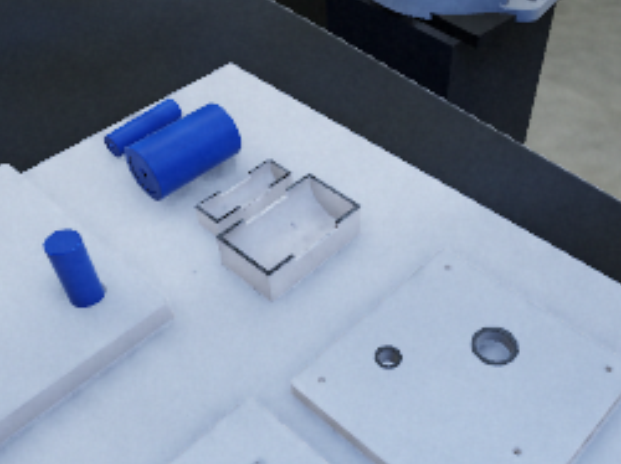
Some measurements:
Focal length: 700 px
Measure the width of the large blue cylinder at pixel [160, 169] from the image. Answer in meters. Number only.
0.032
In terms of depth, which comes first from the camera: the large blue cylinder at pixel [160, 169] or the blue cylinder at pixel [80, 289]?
blue cylinder
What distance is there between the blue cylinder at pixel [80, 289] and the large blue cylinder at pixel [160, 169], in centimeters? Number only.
8.6
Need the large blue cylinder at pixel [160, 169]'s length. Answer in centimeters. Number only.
6.5
